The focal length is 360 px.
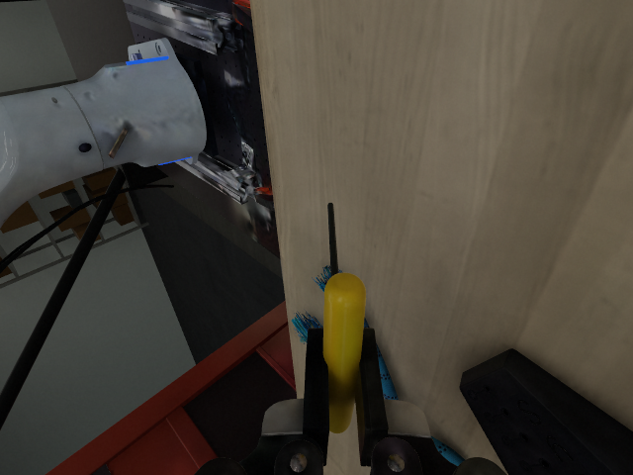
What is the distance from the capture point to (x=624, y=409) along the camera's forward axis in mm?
185

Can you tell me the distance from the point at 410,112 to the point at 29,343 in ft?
2.841

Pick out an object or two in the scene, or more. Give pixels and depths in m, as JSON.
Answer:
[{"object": "blue rope", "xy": [303, 331], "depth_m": 0.385}, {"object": "small yellow hex key", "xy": [338, 303], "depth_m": 0.098}]

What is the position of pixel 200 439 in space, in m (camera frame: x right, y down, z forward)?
(-0.452, 0.791, 1.404)

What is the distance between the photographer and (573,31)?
0.134m

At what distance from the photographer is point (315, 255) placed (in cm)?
34.0

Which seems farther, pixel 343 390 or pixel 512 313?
pixel 512 313

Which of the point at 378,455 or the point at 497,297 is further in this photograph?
the point at 497,297

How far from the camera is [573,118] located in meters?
0.146

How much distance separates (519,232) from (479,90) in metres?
0.075

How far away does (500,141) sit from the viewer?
171mm

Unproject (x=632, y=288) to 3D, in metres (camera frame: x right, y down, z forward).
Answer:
(0.142, 0.023, 0.158)

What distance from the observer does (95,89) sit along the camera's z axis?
17.78 inches

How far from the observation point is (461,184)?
0.644ft

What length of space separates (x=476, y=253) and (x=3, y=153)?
0.486m

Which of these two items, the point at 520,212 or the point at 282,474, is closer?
the point at 282,474

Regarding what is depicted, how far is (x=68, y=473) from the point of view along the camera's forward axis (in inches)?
51.92

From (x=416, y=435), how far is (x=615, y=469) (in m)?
0.161
